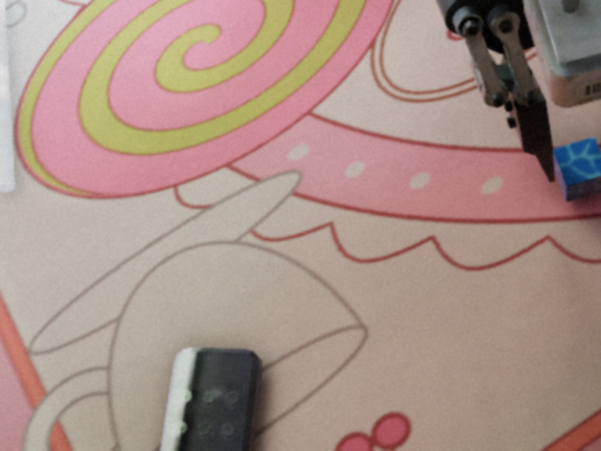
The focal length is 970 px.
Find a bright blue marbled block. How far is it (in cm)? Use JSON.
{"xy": [589, 175], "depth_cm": 43.0}
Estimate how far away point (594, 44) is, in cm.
28.2
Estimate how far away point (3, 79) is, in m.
0.531
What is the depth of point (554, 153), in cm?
43.8
